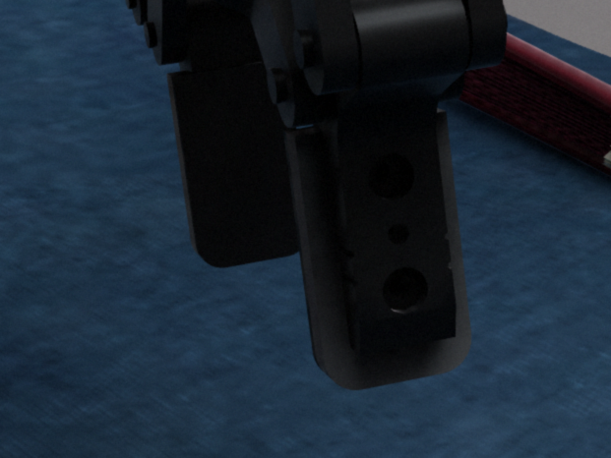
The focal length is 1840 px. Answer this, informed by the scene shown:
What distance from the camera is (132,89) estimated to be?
68.4cm

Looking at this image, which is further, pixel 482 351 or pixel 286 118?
pixel 482 351

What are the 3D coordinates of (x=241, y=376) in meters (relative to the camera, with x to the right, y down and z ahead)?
(-0.018, 0.041, 0.512)

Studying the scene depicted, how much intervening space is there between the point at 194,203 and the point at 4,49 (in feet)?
1.262

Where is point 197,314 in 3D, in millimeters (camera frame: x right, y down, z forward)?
(-32, 25, 540)

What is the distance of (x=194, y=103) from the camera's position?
13.49 inches

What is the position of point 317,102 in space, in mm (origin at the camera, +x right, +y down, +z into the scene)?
(2, -17, 246)

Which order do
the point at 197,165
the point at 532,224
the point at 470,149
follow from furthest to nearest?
1. the point at 470,149
2. the point at 532,224
3. the point at 197,165

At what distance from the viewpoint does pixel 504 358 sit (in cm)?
52.7

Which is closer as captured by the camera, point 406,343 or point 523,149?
point 406,343

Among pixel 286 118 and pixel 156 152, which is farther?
pixel 156 152

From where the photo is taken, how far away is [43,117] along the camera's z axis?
0.659 m

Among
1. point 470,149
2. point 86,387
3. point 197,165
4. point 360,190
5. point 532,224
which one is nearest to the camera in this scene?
point 360,190

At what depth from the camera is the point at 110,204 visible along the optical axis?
1.969ft

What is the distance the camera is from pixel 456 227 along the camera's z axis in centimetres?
26.1

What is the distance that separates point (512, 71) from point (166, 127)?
4.87 inches

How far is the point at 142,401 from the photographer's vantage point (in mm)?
498

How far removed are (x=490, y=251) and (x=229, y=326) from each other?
9.6 cm

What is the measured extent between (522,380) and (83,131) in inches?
8.18

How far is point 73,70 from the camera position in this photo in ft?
2.289

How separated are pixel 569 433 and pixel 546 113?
17.8 centimetres

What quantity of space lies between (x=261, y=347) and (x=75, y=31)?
247mm

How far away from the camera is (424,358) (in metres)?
0.264
